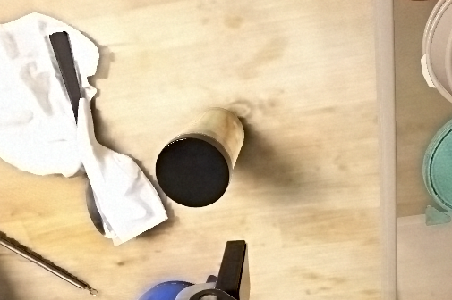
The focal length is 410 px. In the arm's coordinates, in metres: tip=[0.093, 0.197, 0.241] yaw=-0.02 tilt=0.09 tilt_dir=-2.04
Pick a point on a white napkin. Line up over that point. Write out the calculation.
White napkin: at (7, 106)
Spot straight below the gripper: (321, 121)
Error right in the picture ≈ -0.267 m
Error up in the picture ≈ 0.027 m
Picture right, in the arm's axes = (cos(yaw), sin(yaw)) = (cos(-0.02), sin(-0.02)) = (1.000, -0.020)
Picture up, in the arm's axes = (-sin(yaw), cos(yaw)) = (0.020, 1.000)
Move = error right · picture right + error up · picture up = -0.267 · (1.000, -0.020) + 0.027 · (0.020, 1.000) = (-0.266, 0.032) m
Target = tip + move = (0.093, 0.197) + (-0.266, 0.032) = (-0.173, 0.229) m
Distance to move = √((-0.266)² + 0.032²) = 0.268 m
Lined up already (within 0.02 m)? 0.268 ≥ 0.02, so no
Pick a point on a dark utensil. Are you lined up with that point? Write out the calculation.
Dark utensil: at (65, 54)
Spot straight below the gripper: (321, 121)
Error right in the picture ≈ -0.209 m
Error up in the picture ≈ 0.065 m
Picture right, in the arm's axes = (cos(yaw), sin(yaw)) = (cos(-0.02), sin(-0.02)) = (1.000, -0.020)
Picture up, in the arm's axes = (-sin(yaw), cos(yaw)) = (0.020, 1.000)
Move = error right · picture right + error up · picture up = -0.209 · (1.000, -0.020) + 0.065 · (0.020, 1.000) = (-0.208, 0.069) m
Target = tip + move = (0.093, 0.197) + (-0.208, 0.069) = (-0.115, 0.266) m
Distance to move = √((-0.208)² + 0.069²) = 0.219 m
Lined up (within 0.02 m)? 0.219 ≥ 0.02, so no
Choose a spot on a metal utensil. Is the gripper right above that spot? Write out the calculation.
Metal utensil: at (81, 286)
Spot straight below the gripper: (321, 121)
Error right in the picture ≈ -0.253 m
Error up in the picture ≈ -0.165 m
Picture right, in the arm's axes = (cos(yaw), sin(yaw)) = (cos(-0.02), sin(-0.02)) = (1.000, -0.020)
Picture up, in the arm's axes = (-sin(yaw), cos(yaw)) = (0.020, 1.000)
Move = error right · picture right + error up · picture up = -0.253 · (1.000, -0.020) + (-0.165) · (0.020, 1.000) = (-0.256, -0.160) m
Target = tip + move = (0.093, 0.197) + (-0.256, -0.160) = (-0.163, 0.037) m
Distance to move = √((-0.256)² + (-0.160)²) = 0.302 m
Lined up (within 0.02 m)? 0.302 ≥ 0.02, so no
